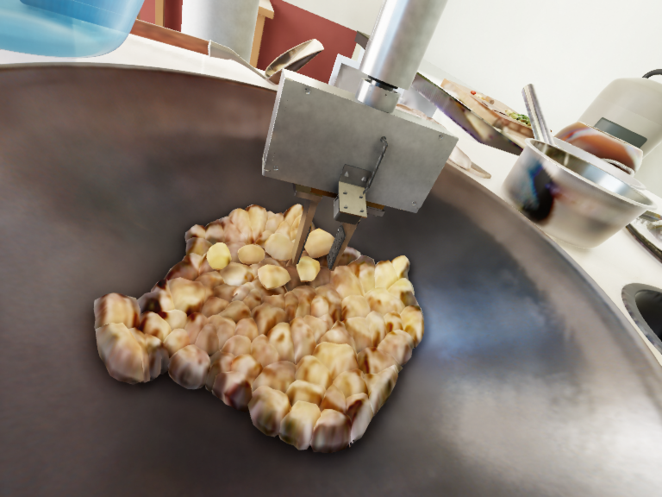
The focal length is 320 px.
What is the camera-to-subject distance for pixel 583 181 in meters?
0.37

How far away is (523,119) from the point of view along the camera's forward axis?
103.2 cm

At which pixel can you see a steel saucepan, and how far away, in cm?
[531, 185], 41.2 cm

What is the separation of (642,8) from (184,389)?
1909 mm

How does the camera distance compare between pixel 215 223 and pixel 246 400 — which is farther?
pixel 215 223

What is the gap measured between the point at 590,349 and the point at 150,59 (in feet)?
1.93

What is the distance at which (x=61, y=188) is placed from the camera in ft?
0.91

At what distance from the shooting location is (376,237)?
453mm

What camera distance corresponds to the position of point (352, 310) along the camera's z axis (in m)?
0.36

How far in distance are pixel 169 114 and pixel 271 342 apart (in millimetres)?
294

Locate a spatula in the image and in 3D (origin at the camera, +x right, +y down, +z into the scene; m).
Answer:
(306, 50), at (-0.041, -0.326, 0.522)

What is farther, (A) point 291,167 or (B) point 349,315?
(B) point 349,315

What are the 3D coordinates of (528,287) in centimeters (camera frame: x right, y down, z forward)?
(21.8, 4.3, 34.8)

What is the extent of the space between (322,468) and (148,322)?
0.18 metres

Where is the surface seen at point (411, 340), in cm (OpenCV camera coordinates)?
(8.7, 9.9, 34.0)

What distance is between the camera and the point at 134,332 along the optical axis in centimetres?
25.1

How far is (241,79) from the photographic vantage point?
18.91 inches

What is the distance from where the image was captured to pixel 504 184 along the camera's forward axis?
1.523 feet

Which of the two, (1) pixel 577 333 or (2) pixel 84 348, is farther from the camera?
(1) pixel 577 333
